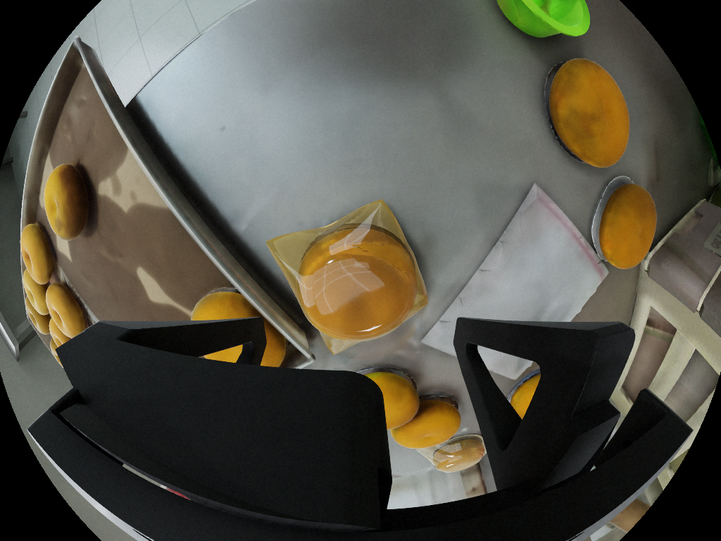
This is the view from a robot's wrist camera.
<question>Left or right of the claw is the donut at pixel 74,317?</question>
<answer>Compared with the jaws, the donut at pixel 74,317 is off to the left.</answer>
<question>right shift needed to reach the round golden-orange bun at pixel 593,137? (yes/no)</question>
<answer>yes</answer>
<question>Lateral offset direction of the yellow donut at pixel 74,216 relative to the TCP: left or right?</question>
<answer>The lateral correction needed for the yellow donut at pixel 74,216 is to the left.</answer>
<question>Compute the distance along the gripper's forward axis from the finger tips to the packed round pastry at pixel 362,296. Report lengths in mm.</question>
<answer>Along the gripper's pointing direction, the packed round pastry at pixel 362,296 lies ahead of the fingertips by 43 millimeters.</answer>
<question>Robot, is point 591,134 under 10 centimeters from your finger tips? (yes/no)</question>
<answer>no</answer>
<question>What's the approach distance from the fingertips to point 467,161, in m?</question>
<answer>In the gripper's forward direction, the gap from the tips to point 467,161 measures 0.064 meters.</answer>
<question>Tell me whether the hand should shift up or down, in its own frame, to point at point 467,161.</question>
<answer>To aim directly at point 467,161, the end effector must shift, in its own frame, up.</answer>
